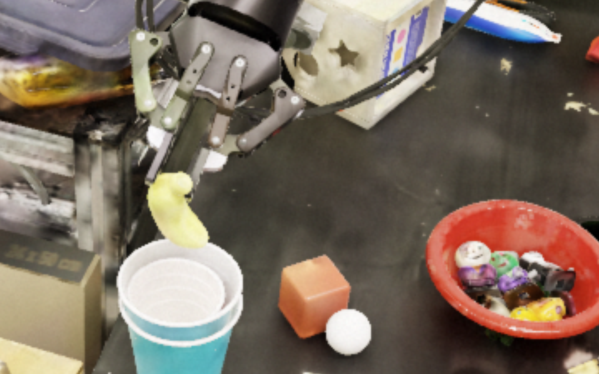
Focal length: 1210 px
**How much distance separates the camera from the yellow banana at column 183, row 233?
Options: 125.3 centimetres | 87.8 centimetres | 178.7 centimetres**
87.8 centimetres

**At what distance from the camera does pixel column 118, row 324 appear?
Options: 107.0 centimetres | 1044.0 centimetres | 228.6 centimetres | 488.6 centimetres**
107.0 centimetres

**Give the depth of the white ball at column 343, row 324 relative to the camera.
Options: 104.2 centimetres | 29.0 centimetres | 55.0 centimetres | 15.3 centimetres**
104.2 centimetres

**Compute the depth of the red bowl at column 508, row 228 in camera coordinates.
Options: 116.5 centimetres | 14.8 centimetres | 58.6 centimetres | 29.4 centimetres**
116.5 centimetres

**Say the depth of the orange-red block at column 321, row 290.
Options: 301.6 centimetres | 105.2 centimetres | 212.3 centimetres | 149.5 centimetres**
105.2 centimetres

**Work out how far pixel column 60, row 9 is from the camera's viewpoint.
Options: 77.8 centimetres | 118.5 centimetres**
118.5 centimetres

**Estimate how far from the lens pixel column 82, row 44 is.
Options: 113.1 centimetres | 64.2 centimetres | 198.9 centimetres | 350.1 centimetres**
113.1 centimetres

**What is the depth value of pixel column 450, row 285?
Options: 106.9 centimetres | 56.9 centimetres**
106.9 centimetres

